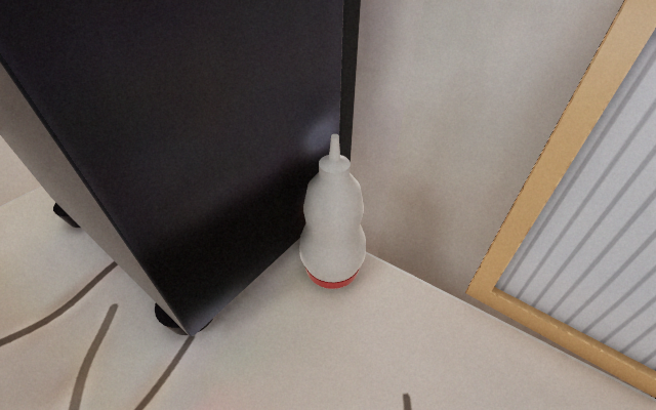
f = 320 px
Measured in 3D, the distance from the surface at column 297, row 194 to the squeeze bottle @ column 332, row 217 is 54 mm.
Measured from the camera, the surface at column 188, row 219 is 188 mm away.
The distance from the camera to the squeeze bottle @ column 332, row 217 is 231 mm.
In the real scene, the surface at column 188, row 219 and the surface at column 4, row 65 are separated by 103 mm, point to point.
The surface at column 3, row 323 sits 273 mm from the camera.
